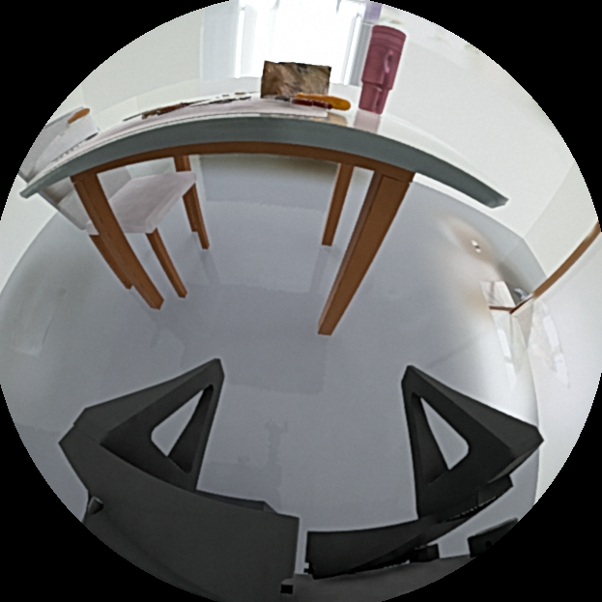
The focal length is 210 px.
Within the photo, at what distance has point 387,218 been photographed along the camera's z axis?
389 millimetres

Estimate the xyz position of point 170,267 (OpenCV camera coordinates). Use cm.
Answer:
(-50.7, -13.3, 71.9)

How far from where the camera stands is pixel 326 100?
8.61 inches

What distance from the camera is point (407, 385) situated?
9.6 centimetres

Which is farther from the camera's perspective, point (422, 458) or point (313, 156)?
point (313, 156)

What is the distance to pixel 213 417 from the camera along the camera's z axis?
93 millimetres

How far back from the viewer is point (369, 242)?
447 mm

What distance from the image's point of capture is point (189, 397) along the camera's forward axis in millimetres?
75

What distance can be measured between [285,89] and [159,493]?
20.31 inches

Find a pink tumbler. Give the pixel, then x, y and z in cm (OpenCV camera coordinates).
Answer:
(373,85), at (17.2, -50.9, 29.9)

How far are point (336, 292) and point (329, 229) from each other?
1.868 ft

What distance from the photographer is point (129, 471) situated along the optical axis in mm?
26

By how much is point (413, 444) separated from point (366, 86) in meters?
0.638

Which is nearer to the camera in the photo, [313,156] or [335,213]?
[313,156]

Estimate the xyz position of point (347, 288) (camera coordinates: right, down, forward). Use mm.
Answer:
(131, -36, 595)

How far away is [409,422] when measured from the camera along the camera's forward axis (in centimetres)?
8.6

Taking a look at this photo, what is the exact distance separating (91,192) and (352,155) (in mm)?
663

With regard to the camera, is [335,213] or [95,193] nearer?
[95,193]
